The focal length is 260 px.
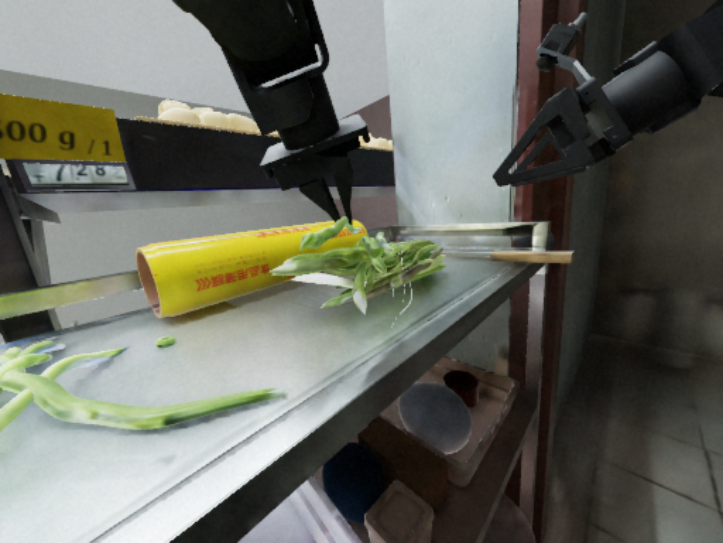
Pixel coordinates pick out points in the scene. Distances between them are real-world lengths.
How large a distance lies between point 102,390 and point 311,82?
0.908 ft

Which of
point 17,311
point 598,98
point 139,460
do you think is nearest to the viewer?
point 139,460

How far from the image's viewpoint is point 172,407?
145mm

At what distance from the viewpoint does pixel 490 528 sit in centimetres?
55.8

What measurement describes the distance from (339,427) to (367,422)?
0.03m

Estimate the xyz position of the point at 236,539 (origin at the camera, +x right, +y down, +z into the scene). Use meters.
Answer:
(-0.053, 0.113, 0.112)

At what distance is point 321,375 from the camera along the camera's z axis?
0.585 ft

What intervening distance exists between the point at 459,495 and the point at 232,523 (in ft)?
1.44

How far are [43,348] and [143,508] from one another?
0.24m

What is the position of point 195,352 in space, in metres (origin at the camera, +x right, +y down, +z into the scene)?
(-0.143, 0.070, 0.228)

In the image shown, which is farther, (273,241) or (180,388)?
(273,241)

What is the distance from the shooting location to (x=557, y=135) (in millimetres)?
239

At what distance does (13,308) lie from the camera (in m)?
0.29

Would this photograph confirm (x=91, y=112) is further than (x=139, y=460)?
Yes

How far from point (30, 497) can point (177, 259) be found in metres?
0.23

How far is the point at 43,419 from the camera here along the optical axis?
16.4cm

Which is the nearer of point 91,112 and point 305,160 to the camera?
point 305,160

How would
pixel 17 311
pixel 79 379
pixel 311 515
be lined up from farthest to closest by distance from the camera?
pixel 311 515 → pixel 17 311 → pixel 79 379

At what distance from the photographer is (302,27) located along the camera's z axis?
174 mm

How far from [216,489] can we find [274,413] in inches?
1.59

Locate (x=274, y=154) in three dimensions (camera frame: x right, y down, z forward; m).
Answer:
(-0.083, -0.111, 0.252)

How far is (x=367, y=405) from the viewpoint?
0.543 feet

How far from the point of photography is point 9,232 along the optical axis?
30.4cm
